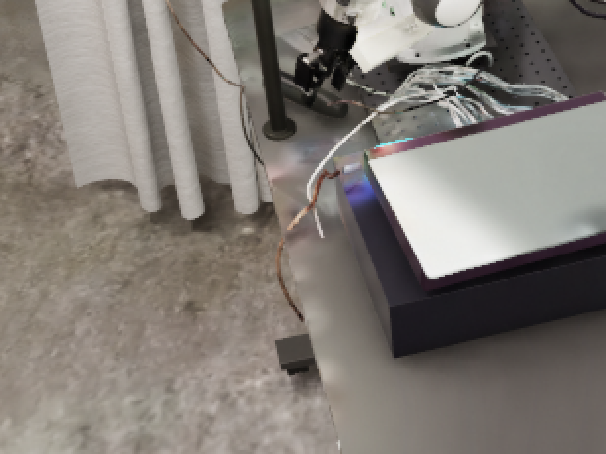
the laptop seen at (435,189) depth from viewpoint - 173 cm
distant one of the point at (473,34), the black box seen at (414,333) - the point at (473,34)
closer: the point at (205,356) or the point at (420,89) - the point at (420,89)
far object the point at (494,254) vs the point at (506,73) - the point at (506,73)
